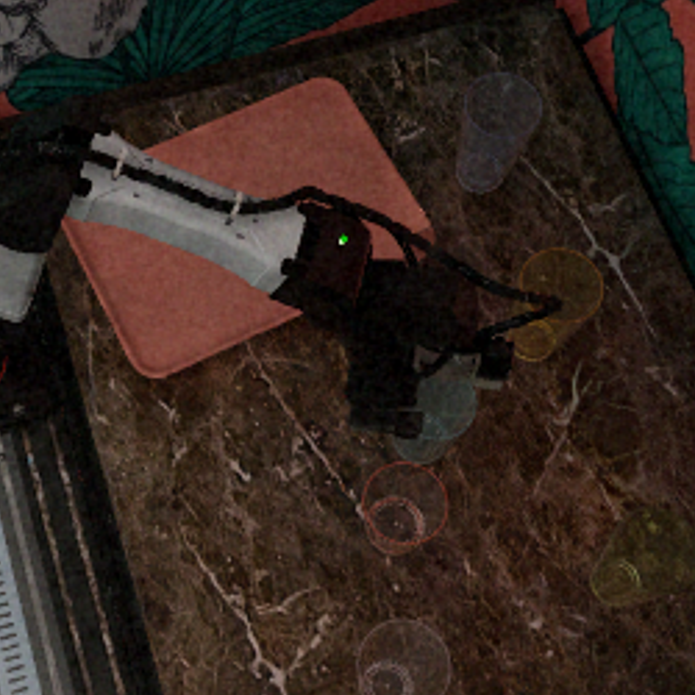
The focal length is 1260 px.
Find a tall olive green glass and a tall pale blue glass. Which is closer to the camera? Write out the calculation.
Tall olive green glass: at (665, 549), depth ≈ 121.8 cm
Tall pale blue glass: at (490, 129), depth ≈ 143.4 cm
Depths: 121.8 < 143.4
Closer: tall olive green glass
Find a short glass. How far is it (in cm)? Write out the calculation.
Pixel: (412, 501)
Endpoints: (404, 462), (404, 552)
Apparent size = 552 - 462 = 90 px
Real size ≈ 9.1 cm
Depth = focal length × real size / apparent size = 1260 × 9.1 / 90 = 127.4 cm
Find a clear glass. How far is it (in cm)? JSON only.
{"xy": [412, 657], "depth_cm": 121.1}
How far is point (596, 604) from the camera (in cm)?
128.0
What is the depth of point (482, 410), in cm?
136.0
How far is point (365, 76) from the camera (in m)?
1.522
